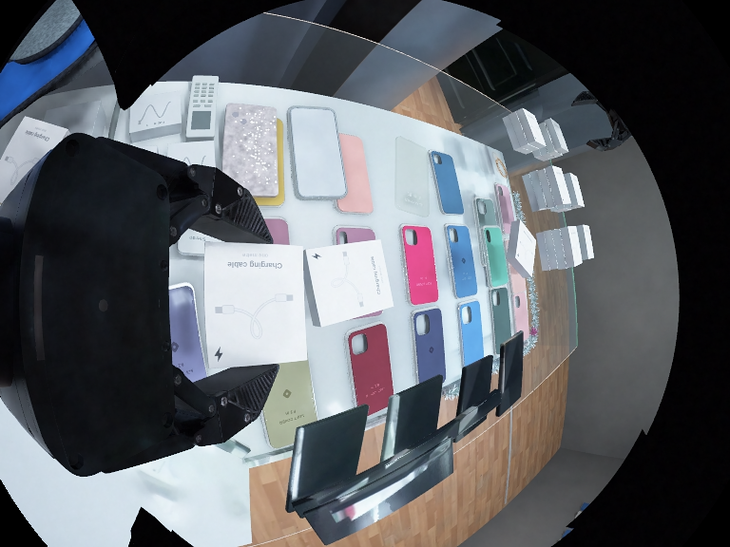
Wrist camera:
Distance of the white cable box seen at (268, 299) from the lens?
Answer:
181 millimetres
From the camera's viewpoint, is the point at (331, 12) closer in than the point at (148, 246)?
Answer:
no
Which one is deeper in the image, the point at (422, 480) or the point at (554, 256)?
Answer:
the point at (554, 256)
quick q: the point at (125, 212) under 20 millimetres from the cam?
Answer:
no
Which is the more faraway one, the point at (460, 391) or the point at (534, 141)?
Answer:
the point at (534, 141)
